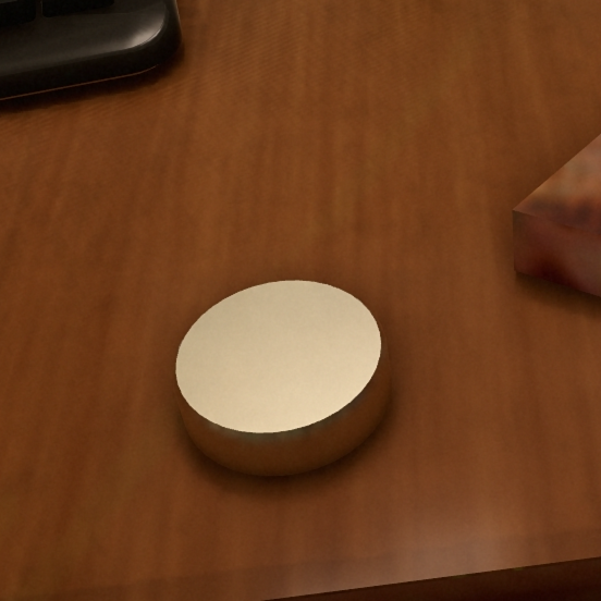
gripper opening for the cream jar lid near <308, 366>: 37 mm
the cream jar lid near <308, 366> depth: 211 mm
